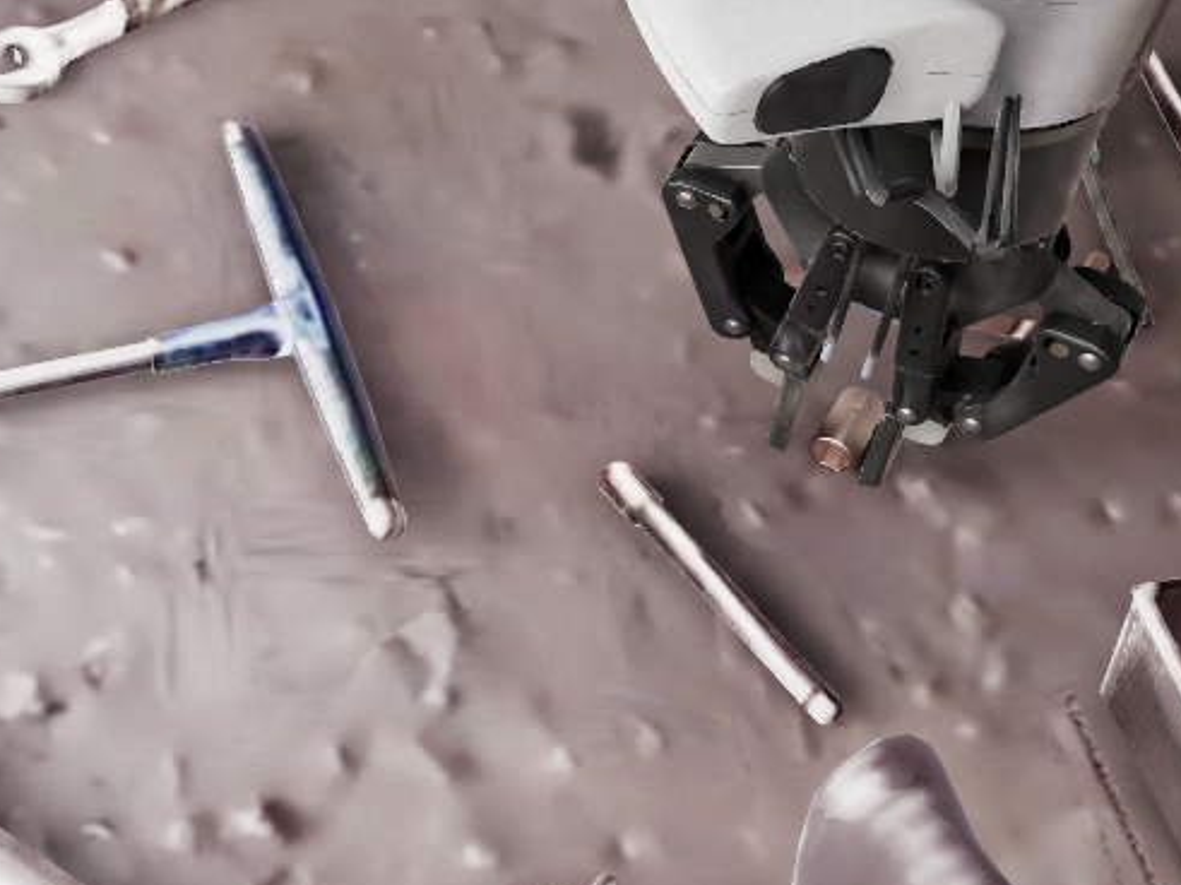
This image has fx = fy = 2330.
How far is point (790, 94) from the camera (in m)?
0.532
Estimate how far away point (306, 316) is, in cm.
73.9
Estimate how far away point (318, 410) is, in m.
0.726
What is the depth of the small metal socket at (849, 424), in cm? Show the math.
Actual span ≈ 2.8 cm
Edge pixels: (825, 466), (870, 390)
Span in pixels = √((870 − 825)² + (466 − 390)²) = 88 px
Distance = focal length × actual span / span in pixels = 2330 × 2.8 / 88 = 74.1 cm
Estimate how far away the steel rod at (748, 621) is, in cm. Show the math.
Actual span ≈ 10.4 cm
Edge pixels: (606, 467), (836, 717)
Span in pixels = √((836 − 606)² + (717 − 467)²) = 340 px
Distance = focal length × actual span / span in pixels = 2330 × 10.4 / 340 = 71.3 cm
